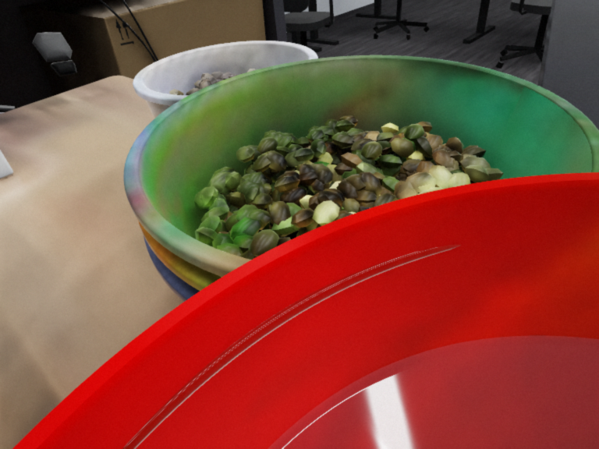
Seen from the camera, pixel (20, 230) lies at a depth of 19.4 cm.
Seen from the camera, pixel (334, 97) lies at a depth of 16.3 cm.
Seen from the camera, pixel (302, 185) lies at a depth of 13.3 cm.
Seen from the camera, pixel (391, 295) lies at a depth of 6.1 cm.
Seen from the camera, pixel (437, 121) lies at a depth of 15.3 cm.
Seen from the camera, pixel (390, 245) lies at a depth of 5.6 cm.
